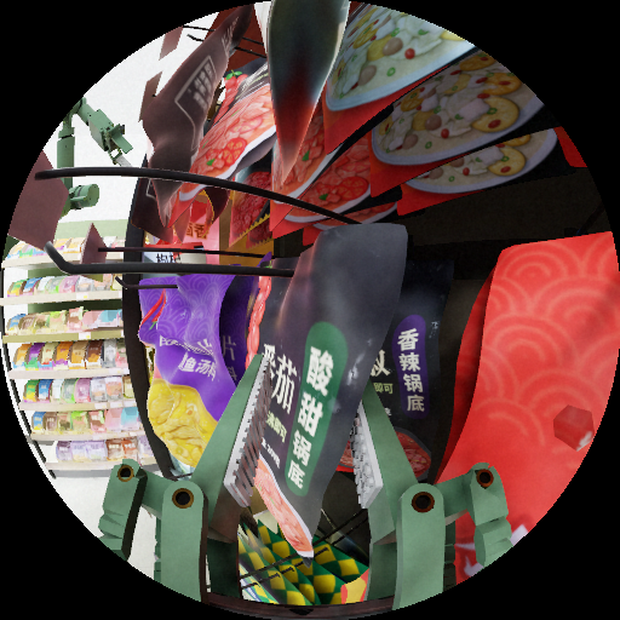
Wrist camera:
Question: In this image, which is closer: the hook near <194, 178> or the food packet near <296, 82>?
Answer: food packet

Question: Tell me how far it is between the hook near <194, 178> and the food packet near <296, 82>. Measure in centimeters.
Answer: 6.6

Question: What depth does the camera see the point at <417, 139> at? Measure in centimeters.
Answer: 8.6

Question: Which has more distance from the camera: the point at <379, 424> or the point at <418, 389>?
Answer: point at <418, 389>

Question: Which has the larger distance to the camera, the point at <164, 417> or the point at <371, 276>?
Answer: point at <164, 417>

Question: From the camera, how far is the point at <326, 274>? Measure in centimeters.
Answer: 7.6

Question: Estimate the camera's range to the point at <423, 127>. Measure in centimeters.
Answer: 7.9

Question: Straight-line distance, the point at <379, 424> to the point at <326, 274>? Measure in centimeters.
Answer: 5.5

